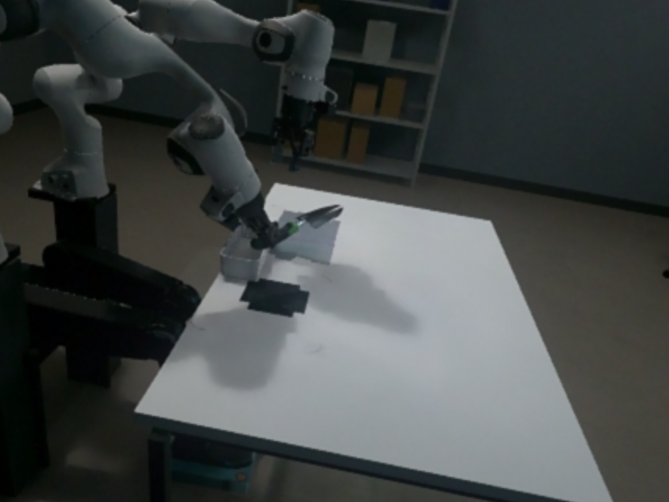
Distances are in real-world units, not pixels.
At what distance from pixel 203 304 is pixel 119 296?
0.618 metres

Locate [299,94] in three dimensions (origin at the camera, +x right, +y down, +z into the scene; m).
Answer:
(-0.078, -0.345, 1.202)

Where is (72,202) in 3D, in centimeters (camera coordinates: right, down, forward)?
(-80.6, -14.9, 163.9)

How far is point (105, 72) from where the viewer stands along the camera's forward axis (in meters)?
0.988

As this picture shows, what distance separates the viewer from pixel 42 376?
77.30 inches

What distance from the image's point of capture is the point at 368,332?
1.207 m

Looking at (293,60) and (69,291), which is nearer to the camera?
(293,60)

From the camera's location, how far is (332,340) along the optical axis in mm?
1158

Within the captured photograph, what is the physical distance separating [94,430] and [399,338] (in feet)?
3.869

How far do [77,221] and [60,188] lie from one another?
0.367ft

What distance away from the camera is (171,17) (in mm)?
1250

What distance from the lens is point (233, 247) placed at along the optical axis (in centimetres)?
144.0

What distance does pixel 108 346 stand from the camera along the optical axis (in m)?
1.455

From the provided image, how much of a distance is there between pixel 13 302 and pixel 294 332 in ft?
2.449

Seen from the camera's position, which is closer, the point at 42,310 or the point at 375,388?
the point at 375,388

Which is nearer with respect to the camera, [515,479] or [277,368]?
[515,479]

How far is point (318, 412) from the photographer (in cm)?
95.6

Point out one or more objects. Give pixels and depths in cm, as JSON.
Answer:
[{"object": "garden trowel", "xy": [327, 213], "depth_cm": 134.6}]
